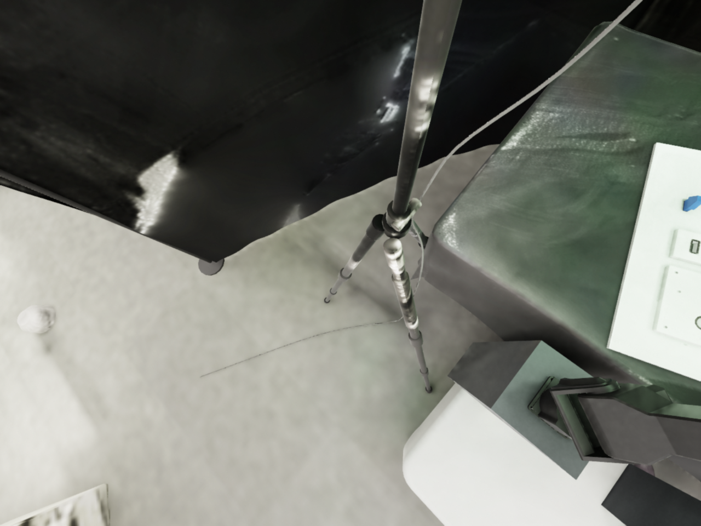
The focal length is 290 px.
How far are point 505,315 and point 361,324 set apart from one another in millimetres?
735

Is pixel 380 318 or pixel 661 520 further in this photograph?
pixel 380 318

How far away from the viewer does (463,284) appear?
650 millimetres

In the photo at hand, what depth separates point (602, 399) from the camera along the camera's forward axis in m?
0.337

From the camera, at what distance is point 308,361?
127.8cm

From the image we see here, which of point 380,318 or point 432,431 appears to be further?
point 380,318

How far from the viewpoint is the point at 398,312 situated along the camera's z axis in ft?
4.146

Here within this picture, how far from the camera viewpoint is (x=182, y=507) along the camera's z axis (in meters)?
1.213

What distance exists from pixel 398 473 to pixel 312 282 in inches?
32.70

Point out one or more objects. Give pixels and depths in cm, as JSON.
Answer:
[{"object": "light stand", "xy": [423, 80], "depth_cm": 18.7}]

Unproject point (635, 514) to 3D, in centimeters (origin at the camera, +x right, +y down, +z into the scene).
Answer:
(69.5, 61.3, 71.6)

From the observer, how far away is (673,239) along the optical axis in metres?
0.478

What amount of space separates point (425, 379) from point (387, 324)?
0.306 metres

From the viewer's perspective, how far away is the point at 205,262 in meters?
1.491

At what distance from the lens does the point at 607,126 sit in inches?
21.89

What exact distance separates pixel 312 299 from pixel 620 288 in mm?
1073

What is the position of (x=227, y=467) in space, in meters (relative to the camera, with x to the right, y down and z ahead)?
(-0.513, 0.853, 1.222)

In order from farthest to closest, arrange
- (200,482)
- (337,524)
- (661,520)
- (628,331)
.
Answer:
(200,482)
(337,524)
(661,520)
(628,331)
